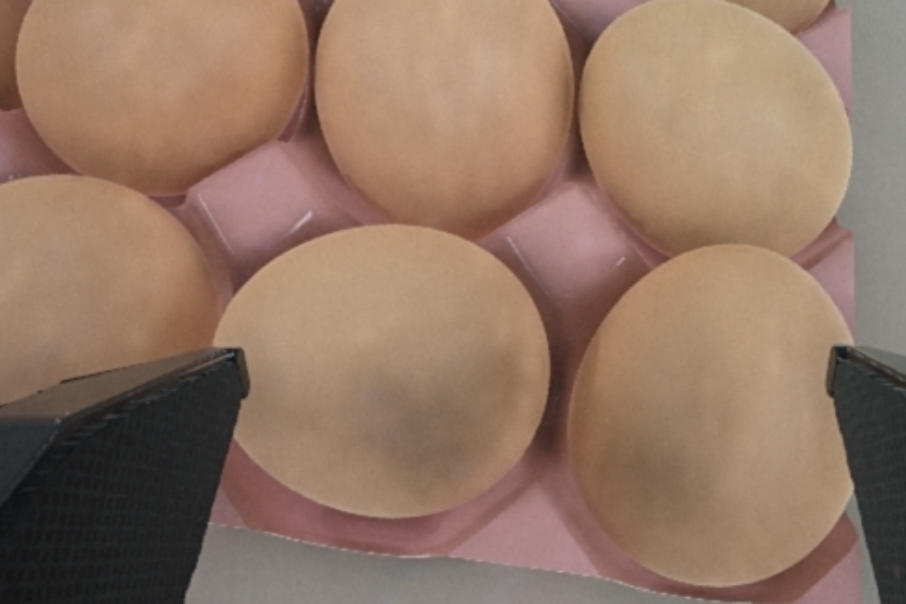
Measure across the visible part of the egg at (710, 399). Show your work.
Actual size: about 4.5 cm
Opposite edges: (710, 246), (710, 585)
Size in pixels = 585 - 246 = 339 px
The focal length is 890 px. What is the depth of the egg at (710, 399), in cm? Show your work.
Depth = focal length * actual size / size in pixels = 890 * 4.5 / 339 = 11.8 cm
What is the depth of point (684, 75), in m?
0.127
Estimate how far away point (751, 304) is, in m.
0.114
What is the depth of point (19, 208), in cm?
11.6
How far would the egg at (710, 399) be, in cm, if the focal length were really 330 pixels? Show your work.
Depth = focal length * actual size / size in pixels = 330 * 4.5 / 339 = 4.4 cm
